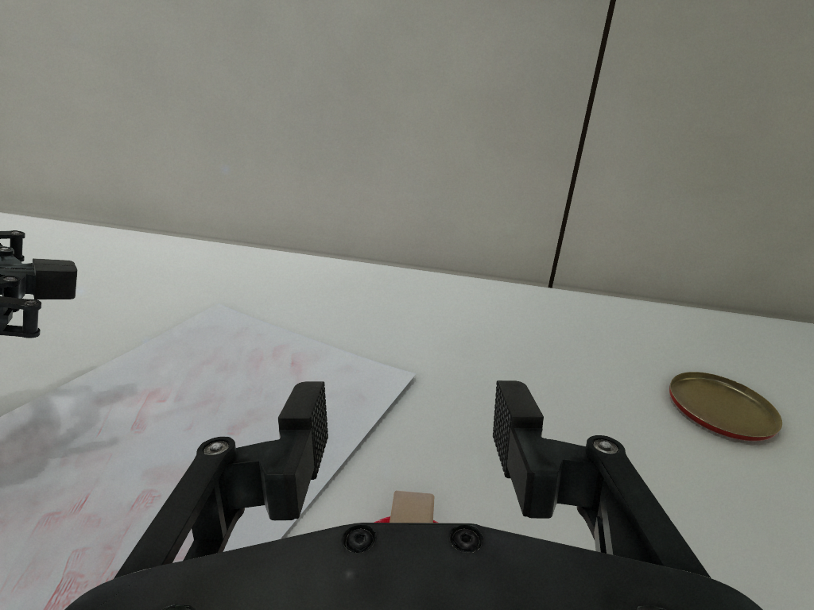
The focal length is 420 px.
Query: So is the gold round lid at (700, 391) left of the fingers, or right of them?
Result: right
Query: what in-plane offset gets the end effector aligned with the spot at (653, 121) in the wrist cam view
Measure in centimeters.
Result: right: 21.9, up: 10.3
Query: What's the spacing between the jaw tips and the spot at (758, 407)? Measure in centimeters.
Result: 31.4
Query: how much do we shift the wrist sideways to center the fingers on the spot at (470, 328)
Measure in centimeters.
Result: right: 5.7
Query: Let me know the depth of the gold round lid. Measure in centimeters.
Result: 31.6
